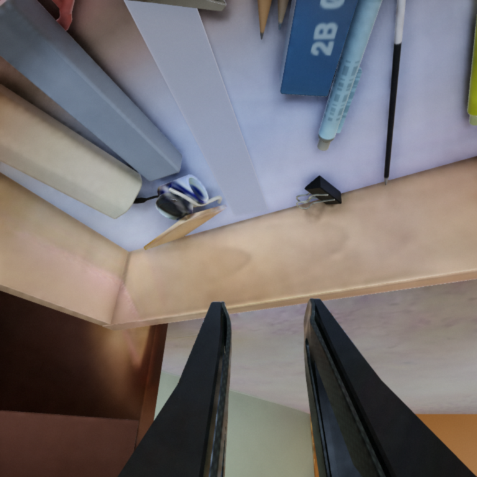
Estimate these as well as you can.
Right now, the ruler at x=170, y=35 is 12.9 centimeters from the gripper tips.
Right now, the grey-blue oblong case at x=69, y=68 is 13.5 centimeters from the gripper tips.
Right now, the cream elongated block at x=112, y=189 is 13.6 centimeters from the gripper tips.
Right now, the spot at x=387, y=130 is 13.9 centimeters from the gripper tips.
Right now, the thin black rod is 13.4 centimeters from the gripper tips.
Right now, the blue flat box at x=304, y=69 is 10.9 centimeters from the gripper tips.
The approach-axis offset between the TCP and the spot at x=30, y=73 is 9.5 centimeters.
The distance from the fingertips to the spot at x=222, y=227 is 17.7 centimeters.
